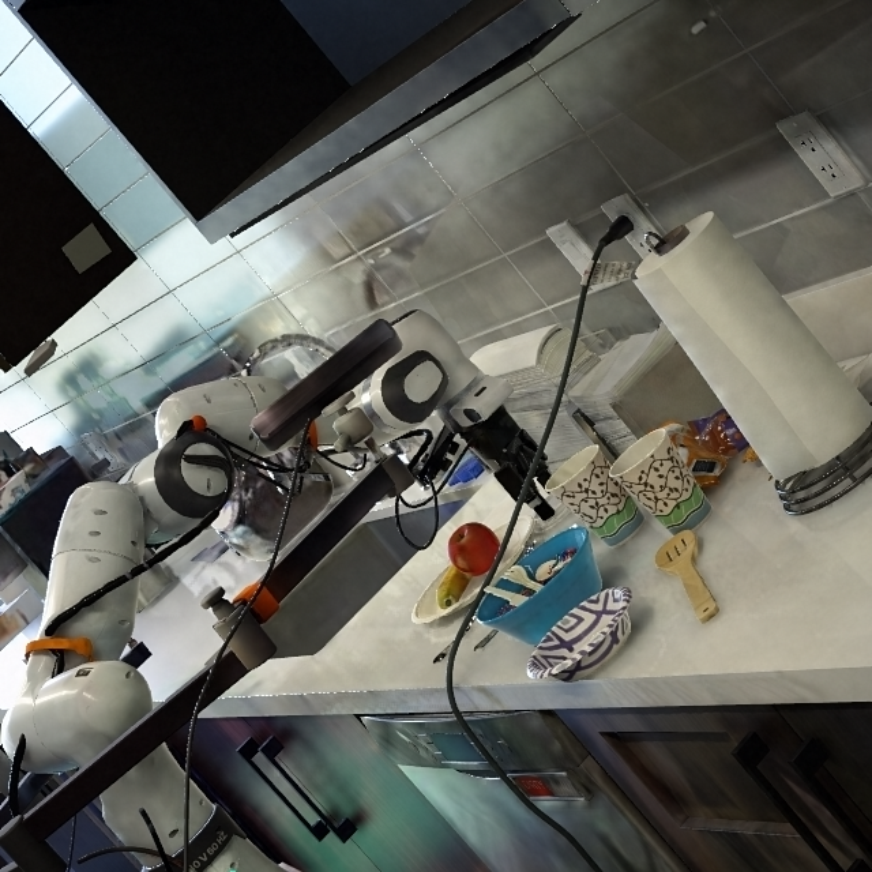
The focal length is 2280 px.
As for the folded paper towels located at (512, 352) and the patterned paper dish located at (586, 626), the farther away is the folded paper towels.
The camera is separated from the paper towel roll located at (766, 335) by 8.1 feet.
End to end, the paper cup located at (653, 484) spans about 0.4 feet.
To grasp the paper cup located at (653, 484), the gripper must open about 0.2 feet.
